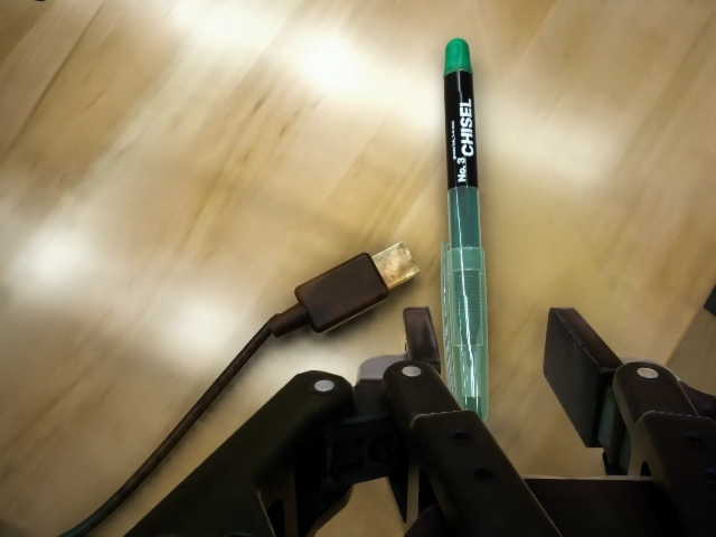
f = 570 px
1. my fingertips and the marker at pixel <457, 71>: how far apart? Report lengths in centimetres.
9.3 centimeters
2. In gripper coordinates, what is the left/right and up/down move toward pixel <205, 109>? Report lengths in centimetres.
left: 9.4 centimeters / up: 6.0 centimeters
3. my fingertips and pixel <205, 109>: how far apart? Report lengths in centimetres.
12.8 centimeters
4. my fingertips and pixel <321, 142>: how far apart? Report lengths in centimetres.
9.0 centimeters
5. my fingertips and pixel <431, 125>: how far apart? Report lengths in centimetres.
8.1 centimeters
